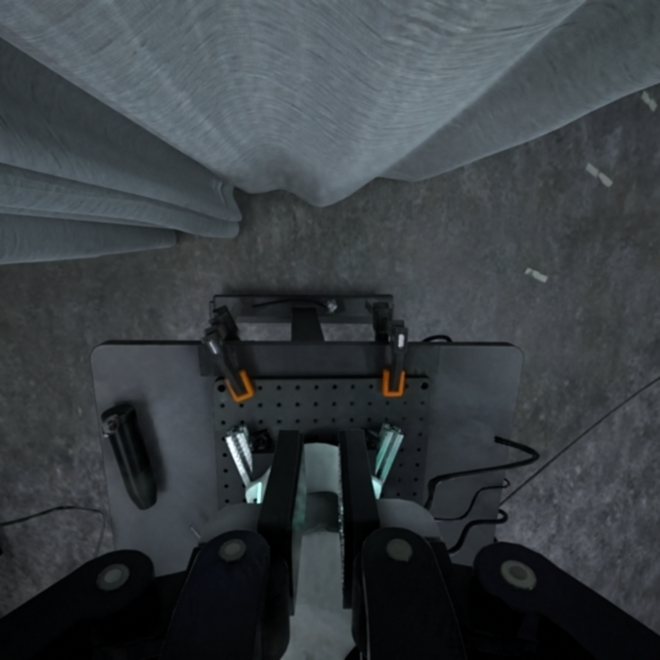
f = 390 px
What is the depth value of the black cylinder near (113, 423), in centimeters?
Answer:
48.1 centimeters
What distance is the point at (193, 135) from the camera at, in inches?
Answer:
17.0 inches
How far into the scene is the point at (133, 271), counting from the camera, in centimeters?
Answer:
130.1 centimeters
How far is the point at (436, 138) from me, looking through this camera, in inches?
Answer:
30.1 inches
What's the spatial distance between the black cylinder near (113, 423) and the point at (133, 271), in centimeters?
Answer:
96.1 centimeters
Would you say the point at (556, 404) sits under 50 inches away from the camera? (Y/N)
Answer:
N
